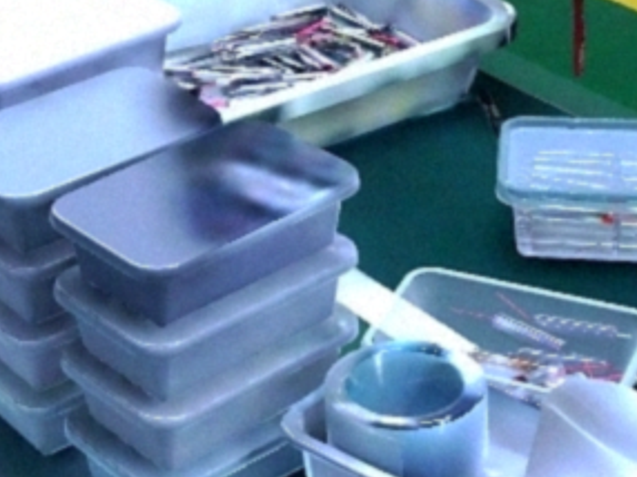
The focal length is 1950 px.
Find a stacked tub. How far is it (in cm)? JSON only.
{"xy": [132, 351], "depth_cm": 115.7}
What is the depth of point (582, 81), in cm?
332.9
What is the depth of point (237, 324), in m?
1.173
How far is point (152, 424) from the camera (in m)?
1.175
